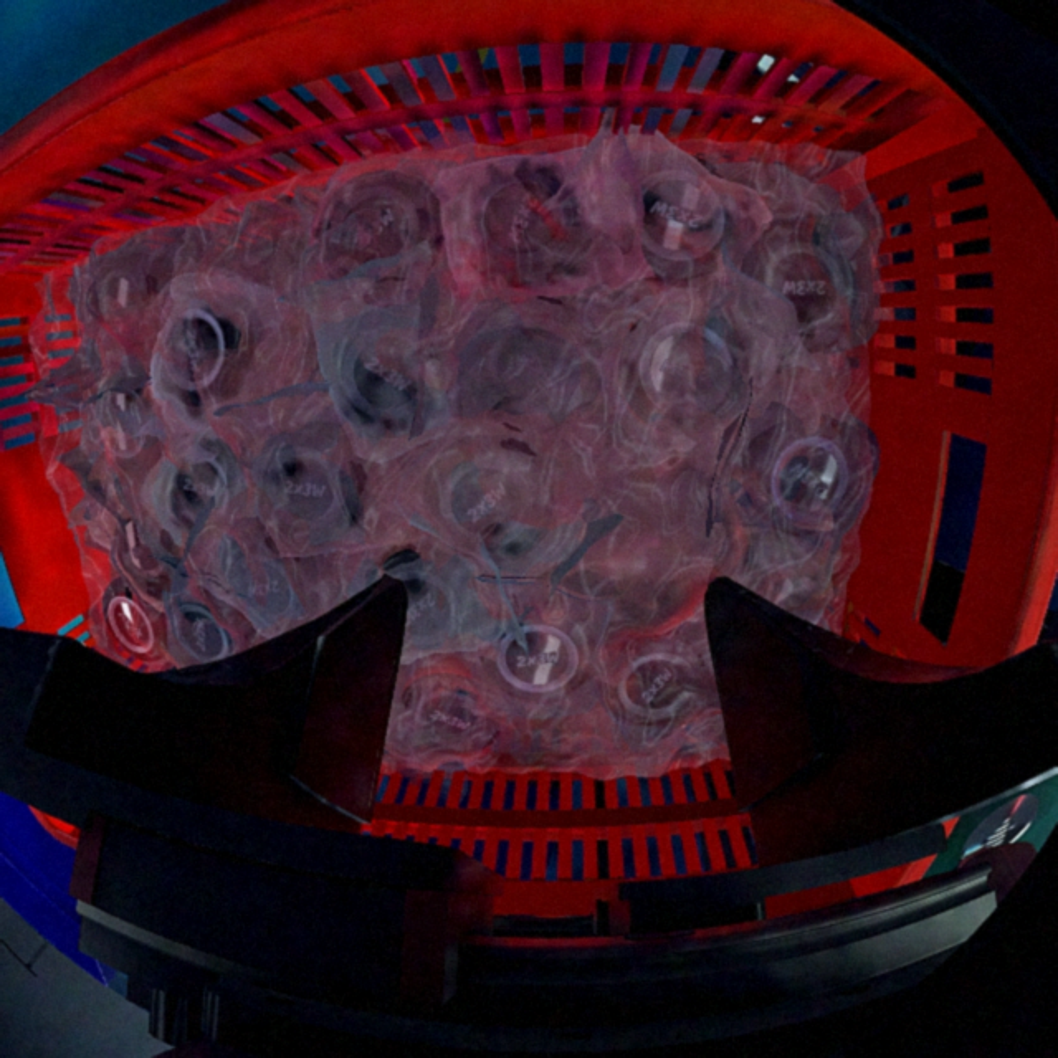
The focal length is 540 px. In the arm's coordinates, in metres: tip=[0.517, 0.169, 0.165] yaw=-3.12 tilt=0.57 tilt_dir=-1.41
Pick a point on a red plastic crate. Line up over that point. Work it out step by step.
Red plastic crate: pixel (557, 710)
Spot straight below the gripper: (575, 459)
Error right in the picture ≈ -0.007 m
Error up in the picture ≈ -0.161 m
Picture right, in the arm's axes = (cos(yaw), sin(yaw)) = (cos(-3.12), sin(-3.12)) = (-1.000, -0.022)
Picture up, in the arm's axes = (-sin(yaw), cos(yaw)) = (0.022, -1.000)
Move = error right × picture right + error up × picture up = -0.007 × (-1.000, -0.022) + (-0.161) × (0.022, -1.000) = (0.003, 0.161) m
New position = tip + move = (0.517, 0.169) + (0.003, 0.161) = (0.520, 0.330) m
Length of the move = √(0.003² + 0.161²) = 0.161 m
Already lined up (within 0.02 m)? 0.161 ≥ 0.02, so no
